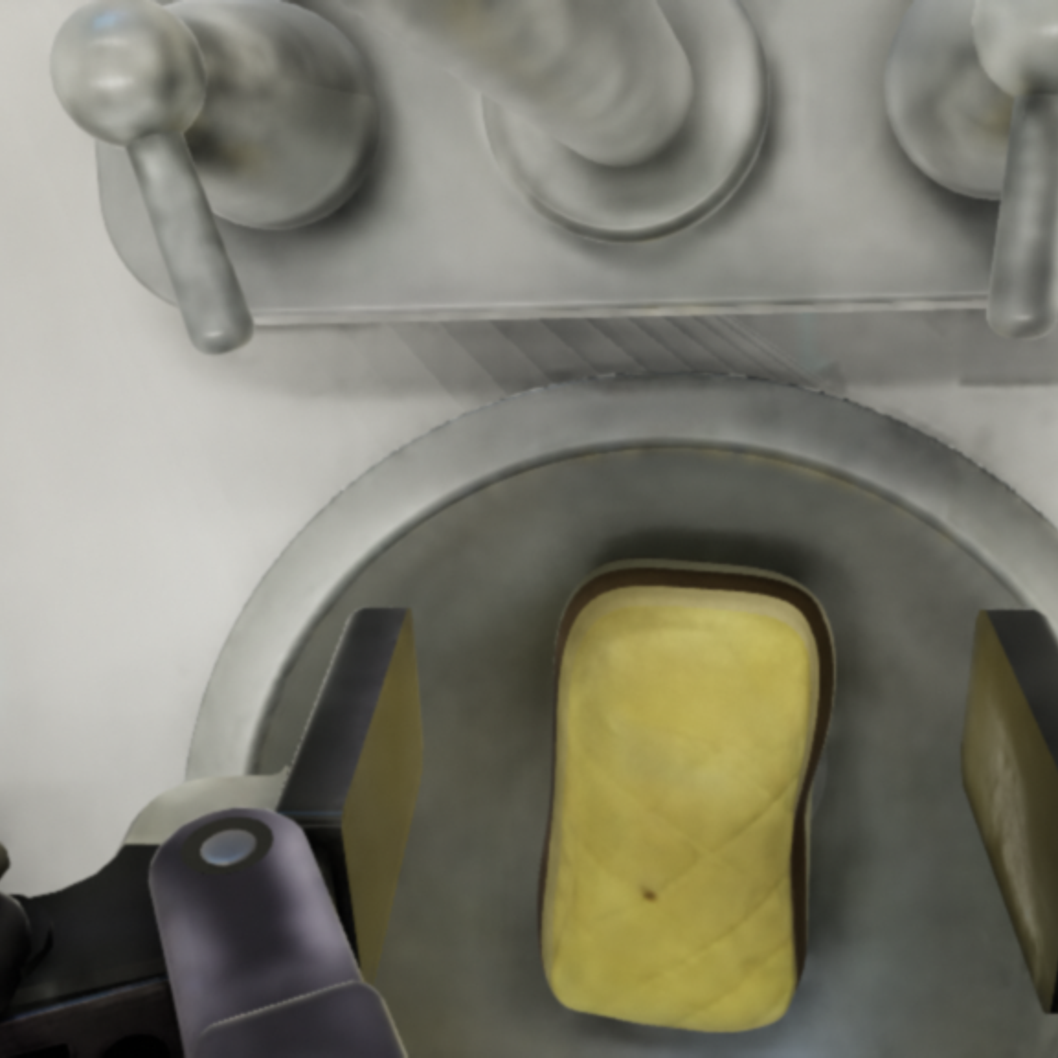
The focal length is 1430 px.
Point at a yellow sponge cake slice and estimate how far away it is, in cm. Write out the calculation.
Pixel: (706, 847)
Edge pixels: (656, 1026), (706, 560)
Size in pixels = sqrt((706 - 656)^2 + (1026 - 560)^2) = 469 px
Physical size ≈ 8.5 cm
Distance = focal length * physical size / size in pixels = 1430 * 8.5 / 469 = 25.9 cm
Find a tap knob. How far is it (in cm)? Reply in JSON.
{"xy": [983, 111], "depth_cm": 16.0}
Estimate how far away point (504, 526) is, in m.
0.254
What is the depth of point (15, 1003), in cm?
10.2
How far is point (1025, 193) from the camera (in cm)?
14.7
